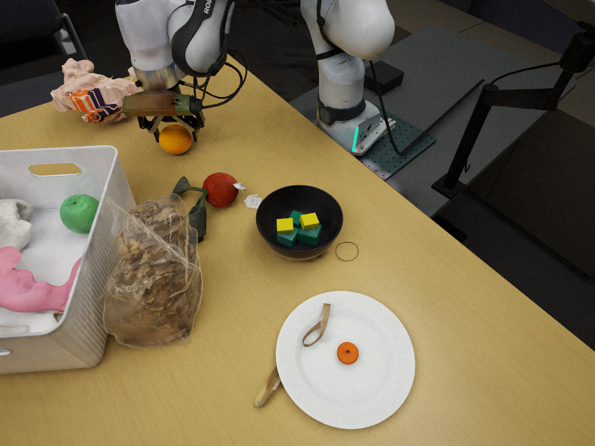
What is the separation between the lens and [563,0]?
0.47 m

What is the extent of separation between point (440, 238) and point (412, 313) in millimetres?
193

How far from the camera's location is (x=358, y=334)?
678mm

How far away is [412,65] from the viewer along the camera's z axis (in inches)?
57.24

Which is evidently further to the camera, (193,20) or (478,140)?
(478,140)

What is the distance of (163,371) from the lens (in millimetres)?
639

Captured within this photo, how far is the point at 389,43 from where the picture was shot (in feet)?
2.62

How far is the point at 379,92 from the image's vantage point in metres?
0.97

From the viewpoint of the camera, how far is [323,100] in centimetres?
97.8

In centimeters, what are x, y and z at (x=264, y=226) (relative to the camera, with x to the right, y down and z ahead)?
(-6.8, 0.7, 79.3)

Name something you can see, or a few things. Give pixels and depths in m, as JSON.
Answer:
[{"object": "black bowl", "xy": [324, 212], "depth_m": 0.823}, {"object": "toy orange", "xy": [171, 134], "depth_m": 0.932}, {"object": "white plate", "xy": [327, 378], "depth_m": 0.631}, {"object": "pale pink crumpled cloth", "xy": [76, 75], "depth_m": 0.986}]

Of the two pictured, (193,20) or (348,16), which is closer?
(193,20)

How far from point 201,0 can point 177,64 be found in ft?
0.40

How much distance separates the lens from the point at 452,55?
4.911 feet

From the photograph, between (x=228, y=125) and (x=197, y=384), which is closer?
(x=197, y=384)

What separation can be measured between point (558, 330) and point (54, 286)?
0.89 m

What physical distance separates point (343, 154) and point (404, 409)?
23.51 inches

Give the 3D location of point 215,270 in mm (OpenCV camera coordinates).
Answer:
(-159, 92, 762)
